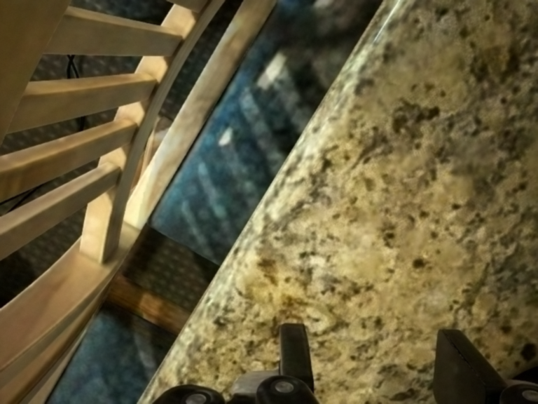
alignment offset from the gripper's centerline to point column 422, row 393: 59 millimeters to the right / 91 millimeters down
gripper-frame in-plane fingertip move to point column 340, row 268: 7 millimeters to the right / 12 millimeters down
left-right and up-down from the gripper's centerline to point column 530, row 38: 94 millimeters to the right / 105 millimeters up
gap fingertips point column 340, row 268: 130 millimeters
